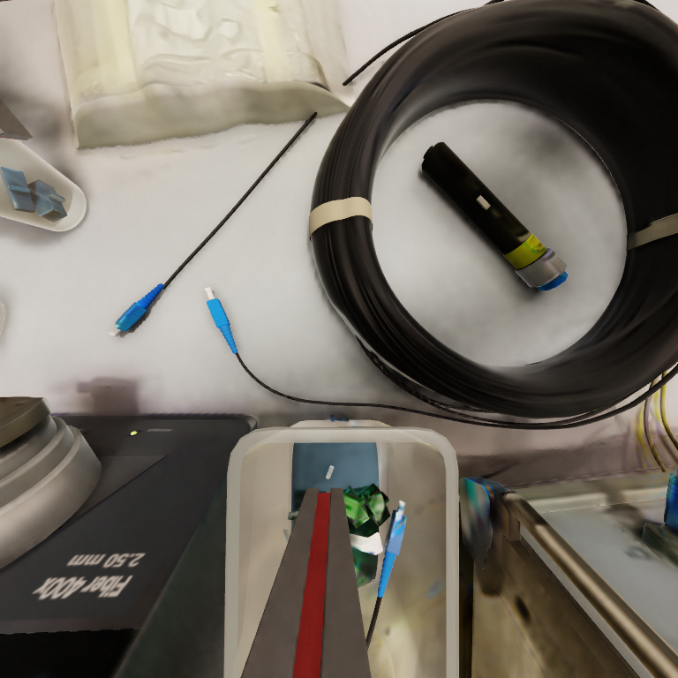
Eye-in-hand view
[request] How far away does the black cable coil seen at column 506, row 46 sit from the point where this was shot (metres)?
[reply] Estimated at 0.16 m.
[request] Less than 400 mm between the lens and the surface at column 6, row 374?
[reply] yes
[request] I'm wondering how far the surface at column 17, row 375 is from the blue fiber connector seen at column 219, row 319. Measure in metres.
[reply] Estimated: 0.17 m.
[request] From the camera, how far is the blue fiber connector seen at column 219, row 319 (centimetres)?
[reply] Roughly 18 cm from the viewpoint.
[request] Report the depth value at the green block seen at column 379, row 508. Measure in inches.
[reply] Around 7 in.
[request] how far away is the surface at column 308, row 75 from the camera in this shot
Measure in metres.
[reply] About 0.17 m from the camera.
